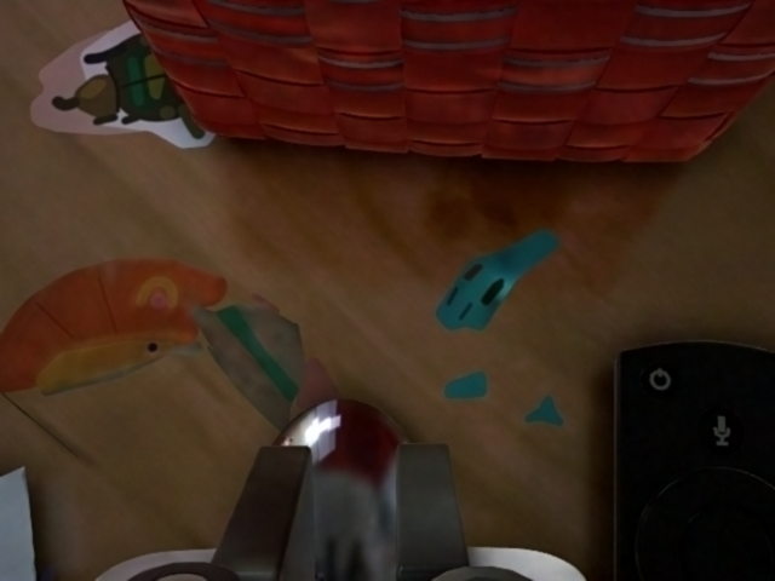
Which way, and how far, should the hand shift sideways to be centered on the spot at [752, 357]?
right by 7.4 centimetres
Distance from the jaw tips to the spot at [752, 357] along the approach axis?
4.6 centimetres
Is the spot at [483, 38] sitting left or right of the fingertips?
right
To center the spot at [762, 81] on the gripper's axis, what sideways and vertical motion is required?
right by 6.9 centimetres and up by 6.2 centimetres
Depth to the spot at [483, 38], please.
12.7 centimetres
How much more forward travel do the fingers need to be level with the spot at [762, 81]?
3.9 centimetres
